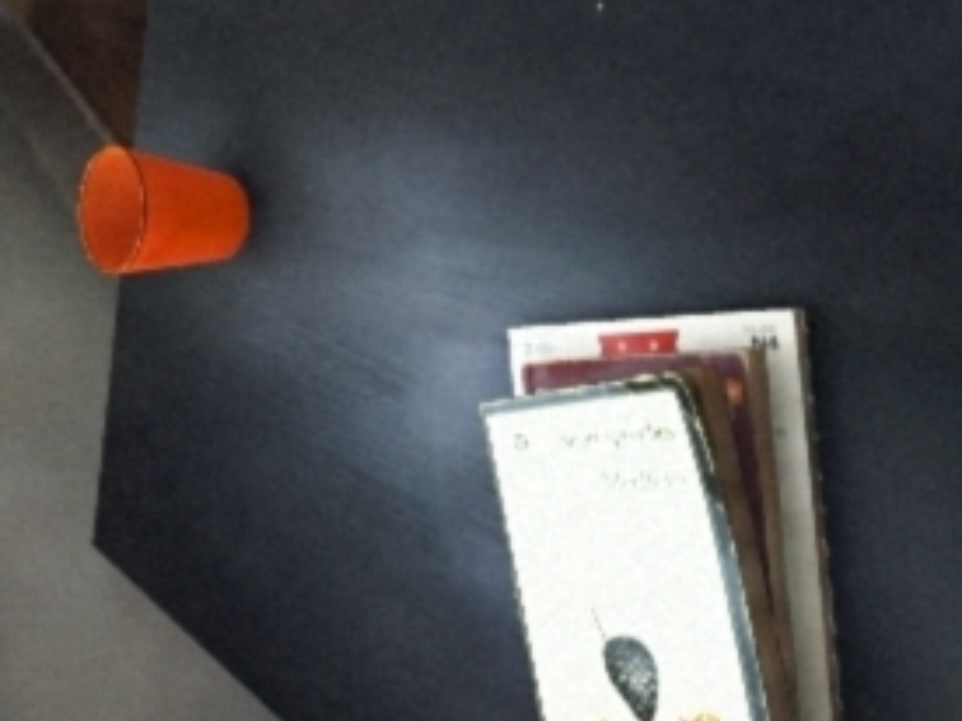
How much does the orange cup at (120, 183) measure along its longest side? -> 10.4 cm
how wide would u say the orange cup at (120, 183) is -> 6.5 cm
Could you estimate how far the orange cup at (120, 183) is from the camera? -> 51.3 cm
